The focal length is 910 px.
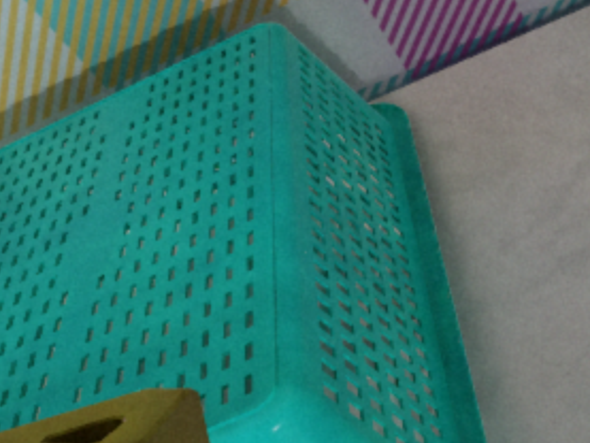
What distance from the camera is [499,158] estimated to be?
517 mm

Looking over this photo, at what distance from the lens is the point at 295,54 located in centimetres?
49.1

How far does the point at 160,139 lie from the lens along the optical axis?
1.540 feet

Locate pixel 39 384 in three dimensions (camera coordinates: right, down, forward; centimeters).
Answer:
(-9.7, 6.2, 37.2)

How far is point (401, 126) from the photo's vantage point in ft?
1.839

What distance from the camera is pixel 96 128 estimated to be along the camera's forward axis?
51.5cm

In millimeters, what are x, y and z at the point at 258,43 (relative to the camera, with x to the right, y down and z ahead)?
(-19, -96, 493)

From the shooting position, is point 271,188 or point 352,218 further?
point 352,218

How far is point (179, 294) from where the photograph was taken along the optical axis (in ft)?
1.205

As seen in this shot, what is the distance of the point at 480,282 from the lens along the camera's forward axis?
475 millimetres

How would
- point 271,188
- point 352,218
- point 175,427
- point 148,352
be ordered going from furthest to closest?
point 352,218 > point 271,188 > point 148,352 > point 175,427

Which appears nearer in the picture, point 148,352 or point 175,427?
point 175,427

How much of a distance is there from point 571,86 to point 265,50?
18.4cm

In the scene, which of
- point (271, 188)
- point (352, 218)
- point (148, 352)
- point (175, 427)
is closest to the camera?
point (175, 427)

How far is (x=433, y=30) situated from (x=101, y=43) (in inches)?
8.35

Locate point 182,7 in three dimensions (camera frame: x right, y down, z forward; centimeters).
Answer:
(-6.8, -13.2, 57.2)

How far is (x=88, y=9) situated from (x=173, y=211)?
0.211 meters

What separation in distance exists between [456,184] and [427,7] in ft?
0.438

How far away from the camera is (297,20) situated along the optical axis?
0.584 metres

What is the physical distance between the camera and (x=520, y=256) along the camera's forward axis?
18.54 inches

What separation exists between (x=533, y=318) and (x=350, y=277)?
117 mm

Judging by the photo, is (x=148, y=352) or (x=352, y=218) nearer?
(x=148, y=352)

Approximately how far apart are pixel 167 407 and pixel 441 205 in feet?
1.449
